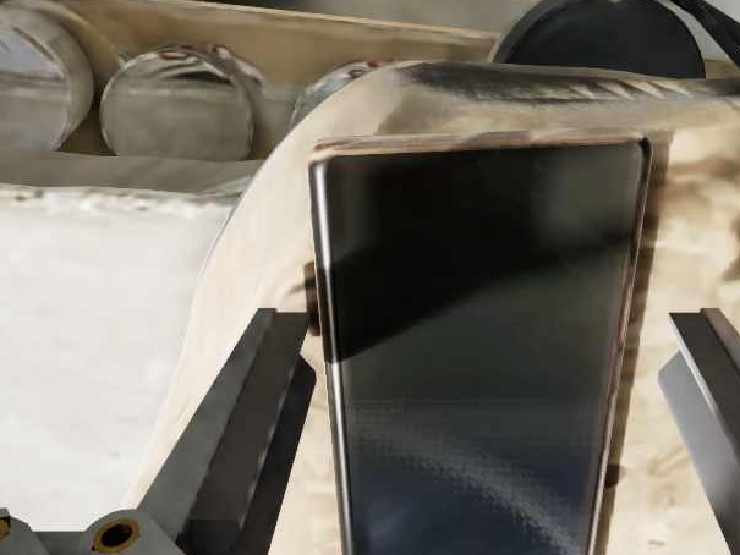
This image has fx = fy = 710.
Say how far the short metallic cylinder near [32, 86] is from the point at [208, 487]. Don't use digits.
three hundred twelve millimetres
Estimate the distance from the camera to the black phone near [442, 498]. Don't use digits.
one hundred ninety-nine millimetres
Depth to the short metallic cylinder near [32, 86], please. Don't use digits.
three hundred sixty-eight millimetres
Depth estimate for the point at [157, 320], please. Don't use digits.
two hundred fifty-six millimetres
dist the black phone near [442, 498] to the point at [473, 14]? Don't use digits.
six hundred thirty millimetres
